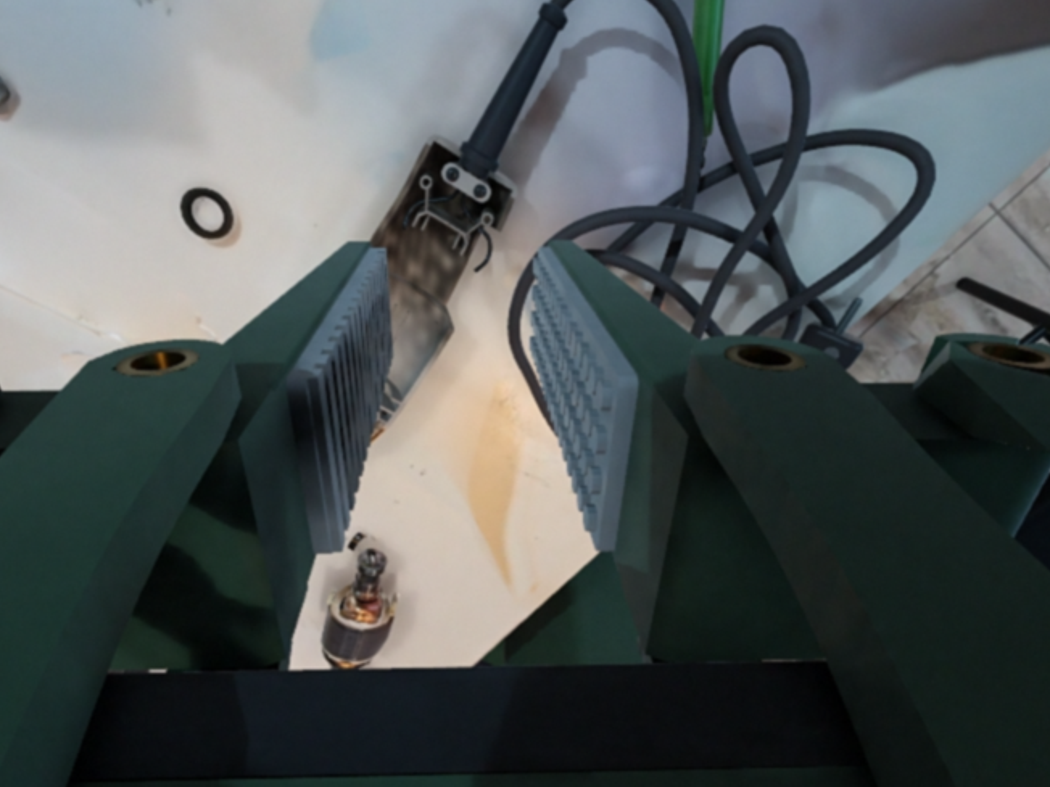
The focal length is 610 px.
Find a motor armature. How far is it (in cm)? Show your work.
Location: (345, 639)
Edge pixels: (327, 601), (392, 619)
Size in pixels = √((392 − 327)² + (619 − 601)²) = 67 px
Physical size ≈ 4.2 cm
Distance = focal length × physical size / size in pixels = 610 × 4.2 / 67 = 38.2 cm
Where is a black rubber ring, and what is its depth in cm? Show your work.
Location: (223, 205)
Edge pixels: (181, 214), (233, 214)
Size in pixels = 233 − 181 = 52 px
Physical size ≈ 2.3 cm
Distance = focal length × physical size / size in pixels = 610 × 2.3 / 52 = 27.0 cm
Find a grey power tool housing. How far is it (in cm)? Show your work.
Location: (435, 222)
Edge pixels: (399, 193), (489, 236)
Size in pixels = √((489 − 399)² + (236 − 193)²) = 100 px
Physical size ≈ 4.0 cm
Distance = focal length × physical size / size in pixels = 610 × 4.0 / 100 = 24.4 cm
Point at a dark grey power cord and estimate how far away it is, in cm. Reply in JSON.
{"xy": [820, 332], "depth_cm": 27.3}
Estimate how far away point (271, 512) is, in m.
0.054
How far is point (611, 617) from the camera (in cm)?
76.1
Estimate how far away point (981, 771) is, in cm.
1.8
